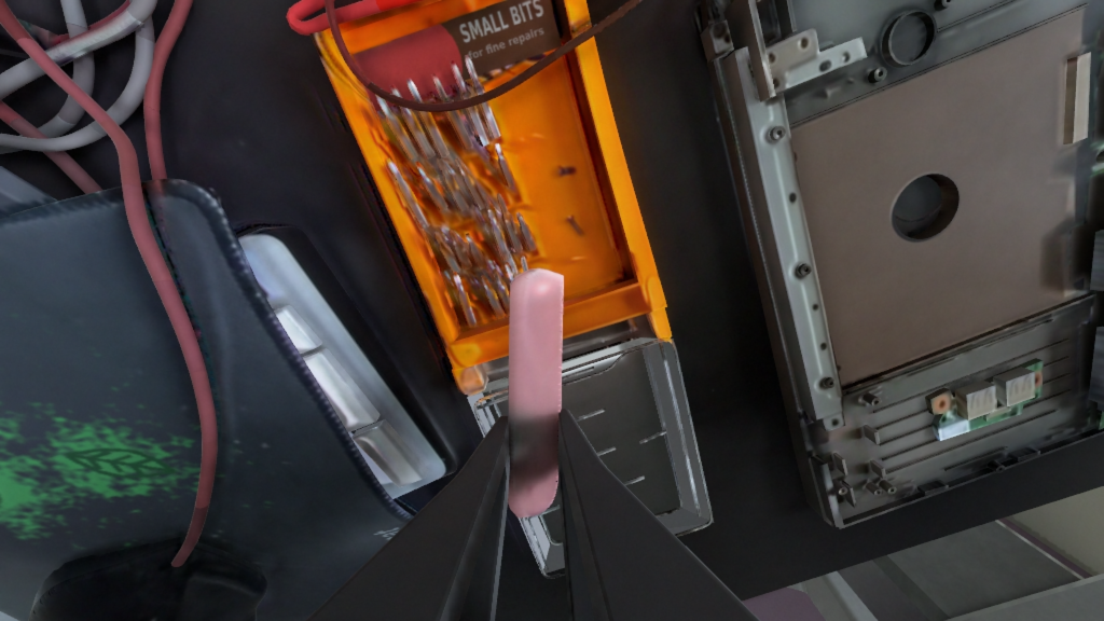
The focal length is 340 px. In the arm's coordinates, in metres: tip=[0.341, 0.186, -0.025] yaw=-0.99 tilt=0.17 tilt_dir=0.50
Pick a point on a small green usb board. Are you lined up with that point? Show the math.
Small green usb board: at (999, 402)
Going straight down, the gripper lands at: (534, 360)
Error right in the picture ~ 0.218 m
Error up in the picture ~ -0.018 m
Picture right, in the arm's axes = (cos(yaw), sin(yaw)) = (cos(-0.99), sin(-0.99)) = (0.549, -0.836)
Picture up, in the arm's axes = (-sin(yaw), cos(yaw)) = (0.836, 0.549)
Move = error right * picture right + error up * picture up = 0.218 * (0.549, -0.836) + (-0.018) * (0.836, 0.549) = (0.105, -0.192) m
New position = tip + move = (0.341, 0.186) + (0.105, -0.192) = (0.446, -0.006) m
Distance to move = sqrt(0.105**2 + (-0.192)**2) = 0.219 m
Lined up (within 0.02 m)? 0.219 >= 0.02, so no
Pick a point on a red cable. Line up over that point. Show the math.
Red cable: at (156, 77)
Going straight down, the gripper lands at: (534, 360)
Error right in the picture ~ -0.128 m
Error up in the picture ~ 0.111 m
Picture right, in the arm's axes = (cos(yaw), sin(yaw)) = (cos(-0.99), sin(-0.99)) = (0.549, -0.836)
Picture up, in the arm's axes = (-sin(yaw), cos(yaw)) = (0.836, 0.549)
Move = error right * picture right + error up * picture up = -0.128 * (0.549, -0.836) + 0.111 * (0.836, 0.549) = (0.023, 0.168) m
New position = tip + move = (0.341, 0.186) + (0.023, 0.168) = (0.364, 0.354) m
Distance to move = sqrt(0.023**2 + 0.168**2) = 0.170 m
Lined up before moving (within 0.02 m)? 0.170 >= 0.02, so no
